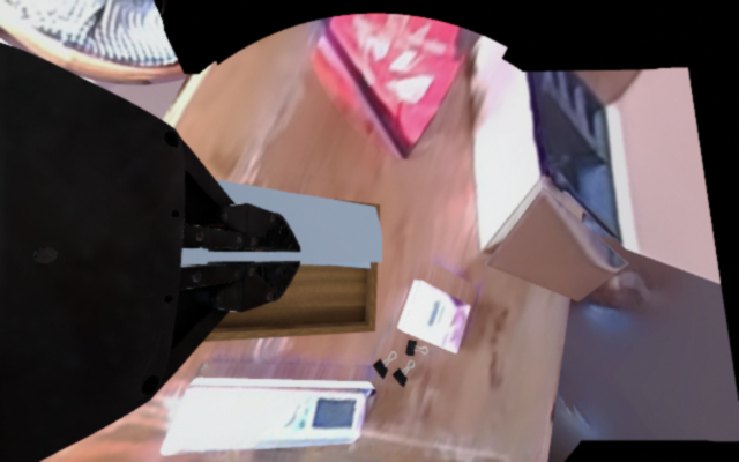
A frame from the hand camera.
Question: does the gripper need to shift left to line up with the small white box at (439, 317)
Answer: no

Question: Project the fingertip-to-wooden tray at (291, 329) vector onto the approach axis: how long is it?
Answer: ~79 mm

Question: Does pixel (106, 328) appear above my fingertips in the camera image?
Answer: no

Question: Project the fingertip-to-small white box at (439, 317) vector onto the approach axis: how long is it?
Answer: ~177 mm

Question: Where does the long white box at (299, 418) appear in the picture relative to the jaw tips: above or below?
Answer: below

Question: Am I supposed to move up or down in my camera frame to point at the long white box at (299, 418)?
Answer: down

